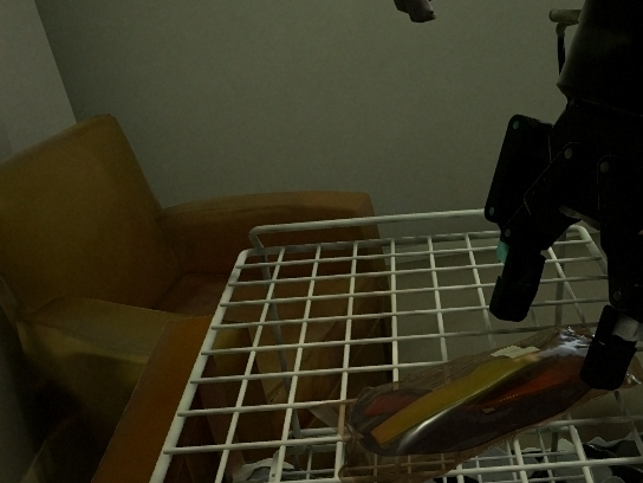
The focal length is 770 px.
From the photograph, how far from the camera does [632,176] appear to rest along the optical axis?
0.32 m

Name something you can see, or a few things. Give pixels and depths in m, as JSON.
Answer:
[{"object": "clear plastic packet", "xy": [453, 394], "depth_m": 0.331}]

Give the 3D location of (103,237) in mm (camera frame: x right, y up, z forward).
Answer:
(-546, 13, 2006)

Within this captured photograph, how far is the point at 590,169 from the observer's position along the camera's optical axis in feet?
1.13

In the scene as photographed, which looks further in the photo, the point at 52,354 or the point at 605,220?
the point at 52,354

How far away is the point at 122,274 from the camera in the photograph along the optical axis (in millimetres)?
2037

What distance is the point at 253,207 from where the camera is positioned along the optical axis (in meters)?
2.05

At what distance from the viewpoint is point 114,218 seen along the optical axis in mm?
2049

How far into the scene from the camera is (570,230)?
21.24 inches

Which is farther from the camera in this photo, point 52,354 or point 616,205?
point 52,354

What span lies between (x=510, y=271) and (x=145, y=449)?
0.46 meters

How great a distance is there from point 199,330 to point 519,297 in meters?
0.56

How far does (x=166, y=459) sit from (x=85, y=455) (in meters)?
1.61

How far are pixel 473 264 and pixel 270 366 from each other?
1.27 metres

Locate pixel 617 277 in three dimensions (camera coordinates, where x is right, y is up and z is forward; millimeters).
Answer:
(127, -16, 318)

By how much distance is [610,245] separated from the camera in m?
0.32

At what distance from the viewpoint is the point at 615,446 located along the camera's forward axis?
0.83 metres
